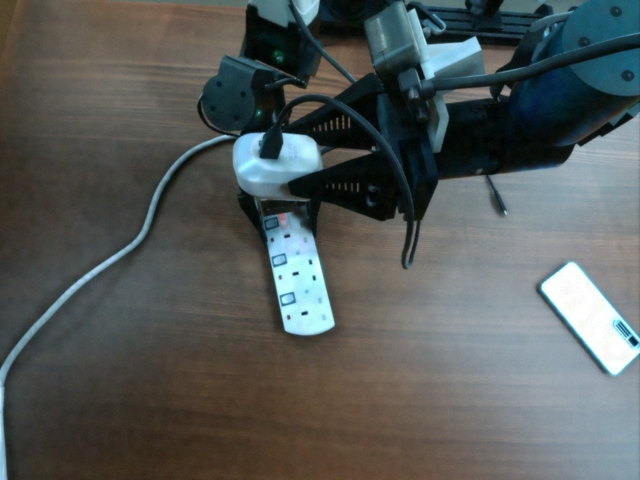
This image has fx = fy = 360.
Operator: Is distance camera to pixel (502, 154) smaller than 20 centimetres? Yes or no?
Robot: No
Operator: Depth to pixel (317, 37), please. (in centimetres)
Robot: 42.3 centimetres
Operator: how far is the phone seen at (582, 311) from the black charger cable seen at (332, 103) in real life
(in centimetres)
Robot: 52.0 centimetres
Operator: What is the depth value of the black charger cable seen at (332, 103) in centimetres?
Robot: 17.6 centimetres
Operator: Taking 30 centimetres as the threshold, is the white power cord seen at (7, 364) beyond it from the camera? Yes or no?
Robot: Yes
